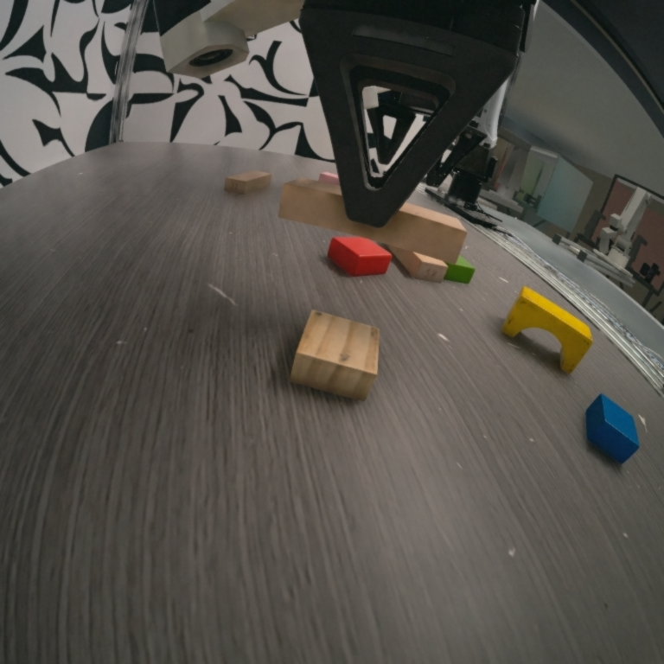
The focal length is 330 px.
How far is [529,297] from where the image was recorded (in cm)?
18.1

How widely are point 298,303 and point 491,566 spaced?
0.456 ft

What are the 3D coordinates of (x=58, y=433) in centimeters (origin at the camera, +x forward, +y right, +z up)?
(7.1, -8.2, -3.1)

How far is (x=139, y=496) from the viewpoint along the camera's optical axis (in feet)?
0.221

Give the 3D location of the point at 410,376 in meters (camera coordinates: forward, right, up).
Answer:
(0.136, 0.034, -0.019)

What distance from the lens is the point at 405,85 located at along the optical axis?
0.109m

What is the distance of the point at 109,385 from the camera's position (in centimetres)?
9.1

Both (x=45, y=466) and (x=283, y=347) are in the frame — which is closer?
(x=45, y=466)

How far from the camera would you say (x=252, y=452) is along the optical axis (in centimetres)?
8.9

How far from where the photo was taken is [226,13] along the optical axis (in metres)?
0.080

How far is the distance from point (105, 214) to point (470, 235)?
443 mm

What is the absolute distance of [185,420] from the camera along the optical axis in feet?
0.299

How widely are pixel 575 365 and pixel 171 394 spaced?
0.733 feet

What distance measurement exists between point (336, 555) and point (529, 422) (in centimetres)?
11.0

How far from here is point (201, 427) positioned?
0.299 ft

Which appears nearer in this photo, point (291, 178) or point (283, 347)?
point (283, 347)

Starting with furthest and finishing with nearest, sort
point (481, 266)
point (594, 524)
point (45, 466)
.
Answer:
point (481, 266) → point (594, 524) → point (45, 466)
